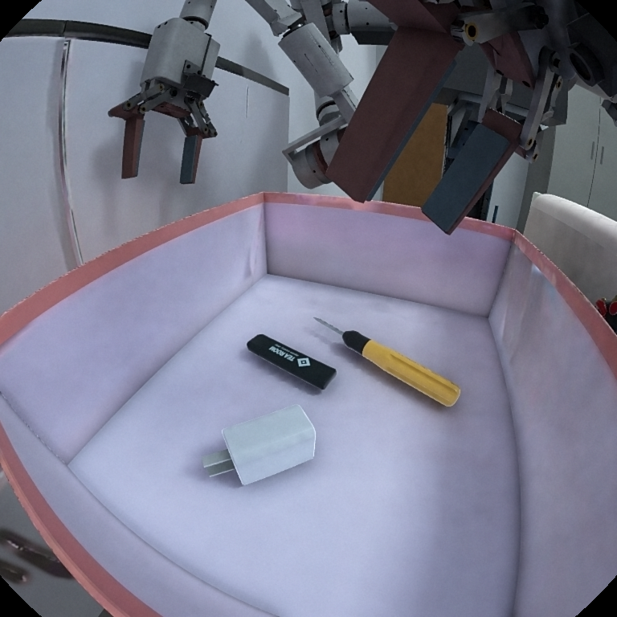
The yellow handled screwdriver at (421, 377) lies at a distance from the black rectangular bar at (318, 377) of about 79 mm.
Along the viewing axis, the yellow handled screwdriver at (421, 377) lies beyond the small white charger at (268, 443) by 70 mm.
Along the camera's viewing axis, the surface at (535, 146) is 94 mm out.
In this image, the depth of the surface at (303, 138) is roughly 355 mm.
The distance from the camera to the surface at (390, 344) is 263 mm.
